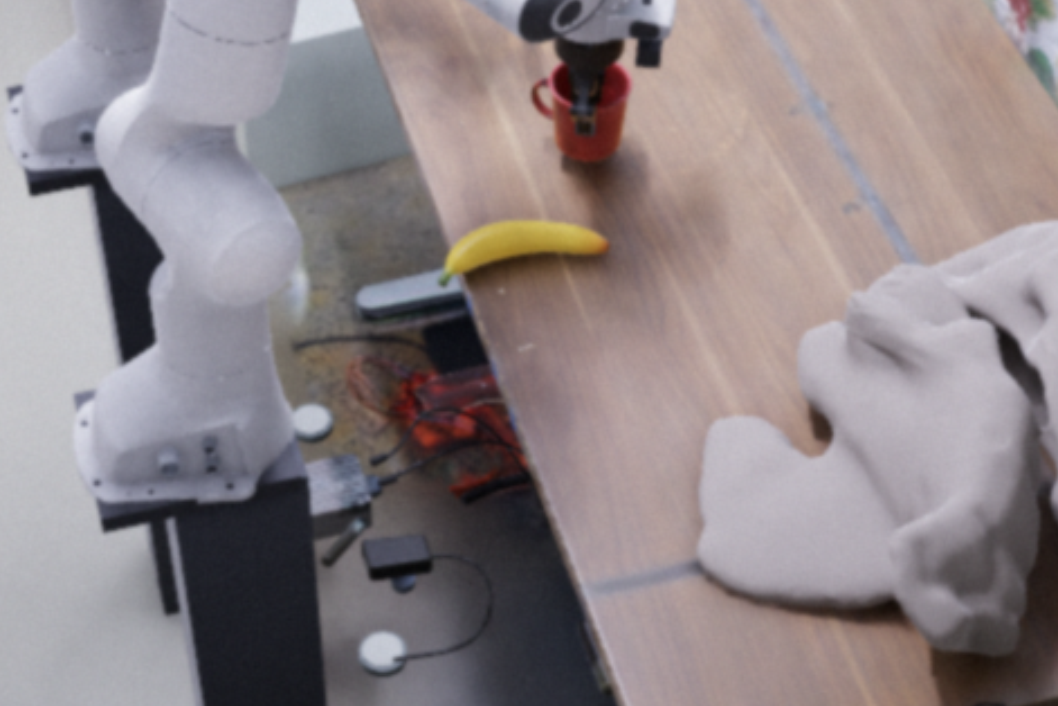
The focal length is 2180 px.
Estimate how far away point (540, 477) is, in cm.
218.6
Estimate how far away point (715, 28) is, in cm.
264.4
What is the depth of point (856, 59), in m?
2.597
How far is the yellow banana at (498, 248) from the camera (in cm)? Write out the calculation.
True size ≈ 16.0 cm
Endpoints: (447, 260), (588, 229)
Size in the image = √((588 - 447)² + (260 - 229)²) = 144 px
Depth = focal length · true size / size in the image = 2180 · 16.0 / 144 = 242.2 cm
